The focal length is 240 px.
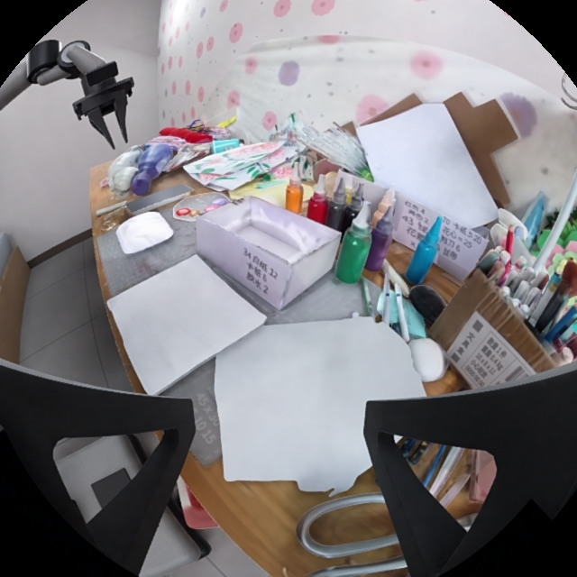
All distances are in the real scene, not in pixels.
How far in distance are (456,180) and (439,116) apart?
0.505 feet

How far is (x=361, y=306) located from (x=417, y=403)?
0.824 feet

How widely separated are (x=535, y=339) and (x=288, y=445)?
8.99 inches

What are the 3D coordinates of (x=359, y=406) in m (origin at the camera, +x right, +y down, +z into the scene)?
(0.060, 0.100, 0.184)

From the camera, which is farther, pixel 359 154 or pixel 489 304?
pixel 359 154

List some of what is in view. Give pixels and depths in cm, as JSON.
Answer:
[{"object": "white box", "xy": [243, 236], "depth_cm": 37.5}, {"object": "large white sheet", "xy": [298, 385], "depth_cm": 20.8}, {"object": "white paper sheet", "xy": [416, 165], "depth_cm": 36.6}]

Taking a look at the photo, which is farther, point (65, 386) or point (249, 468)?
point (249, 468)

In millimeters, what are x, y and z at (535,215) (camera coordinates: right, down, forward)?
(424, -126, 247)

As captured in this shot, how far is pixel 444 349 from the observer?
0.235m

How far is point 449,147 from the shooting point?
33.7 centimetres

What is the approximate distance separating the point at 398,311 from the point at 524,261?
0.167 metres

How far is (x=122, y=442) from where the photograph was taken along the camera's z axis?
51.1cm

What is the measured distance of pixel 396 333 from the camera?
240mm

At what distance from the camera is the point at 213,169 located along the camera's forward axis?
1.753 ft

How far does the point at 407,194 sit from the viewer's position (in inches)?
15.08

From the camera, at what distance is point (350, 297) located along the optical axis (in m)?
0.298

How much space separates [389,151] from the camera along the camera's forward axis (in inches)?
15.28

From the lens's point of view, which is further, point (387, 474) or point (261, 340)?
point (261, 340)
